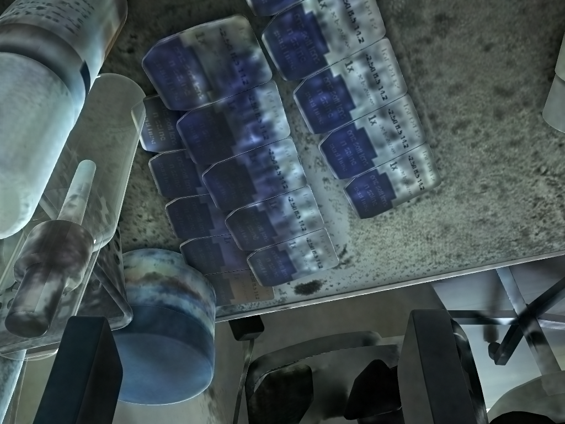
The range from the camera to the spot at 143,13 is 24 cm.
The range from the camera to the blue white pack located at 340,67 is 24 cm.
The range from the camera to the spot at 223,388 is 95 cm.
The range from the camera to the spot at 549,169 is 30 cm.
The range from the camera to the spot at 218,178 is 27 cm.
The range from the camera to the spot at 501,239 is 33 cm.
